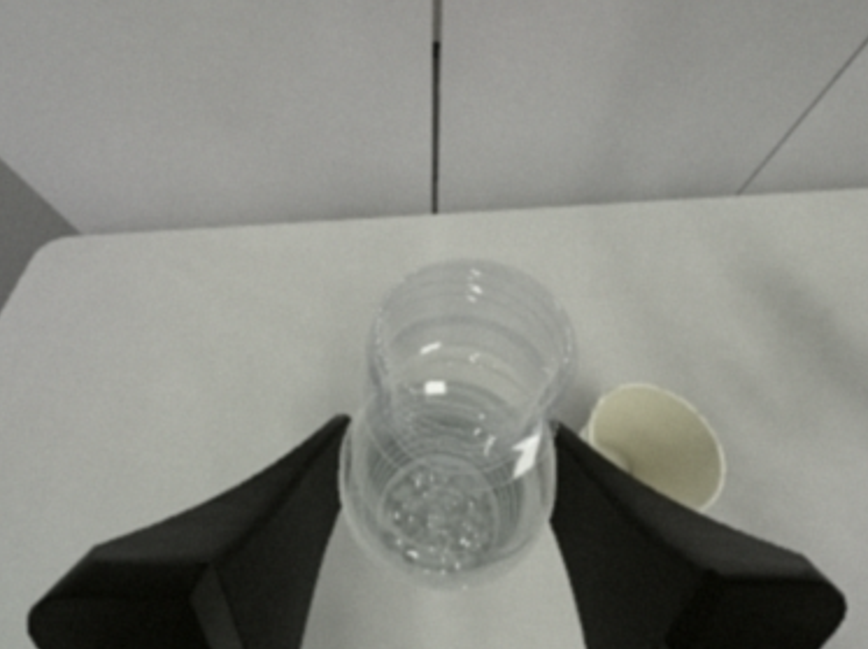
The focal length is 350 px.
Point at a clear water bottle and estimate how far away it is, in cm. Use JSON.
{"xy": [480, 389], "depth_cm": 11.7}
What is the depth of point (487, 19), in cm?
28.5
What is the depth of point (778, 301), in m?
0.371
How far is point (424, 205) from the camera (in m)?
0.427
